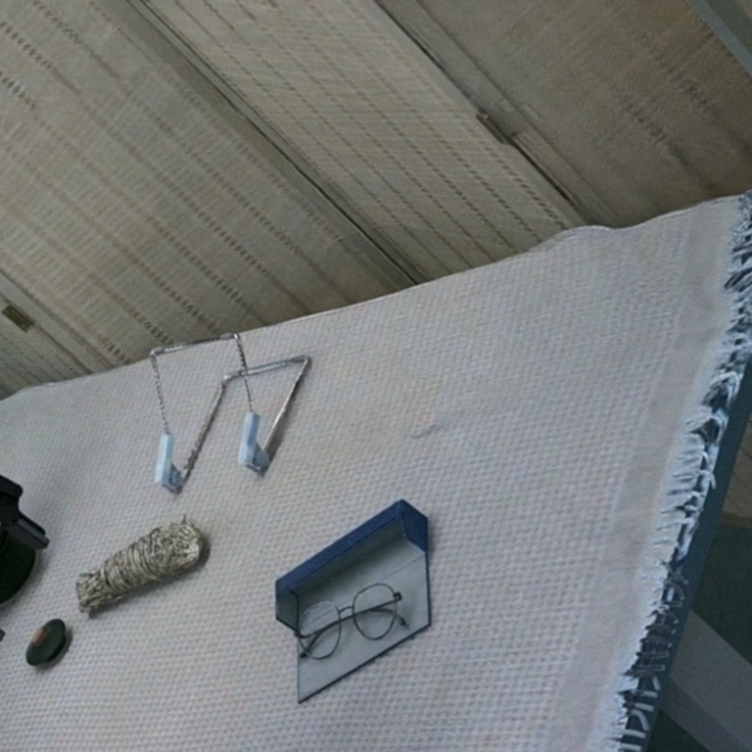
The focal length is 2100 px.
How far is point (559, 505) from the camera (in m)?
1.90
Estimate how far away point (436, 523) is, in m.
2.01
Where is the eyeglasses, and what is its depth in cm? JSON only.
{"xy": [371, 616], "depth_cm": 196.0}
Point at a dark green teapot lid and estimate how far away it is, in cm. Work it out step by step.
Location: (44, 648)
Edge pixels: (32, 665), (62, 620)
Span in the image = sqrt((62 - 32)**2 + (665 - 620)**2) = 54 px
Actual span ~ 5.9 cm
Distance from the camera = focal length * actual span / span in the image = 2100 * 5.9 / 54 = 229.4 cm
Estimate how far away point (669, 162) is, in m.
2.26
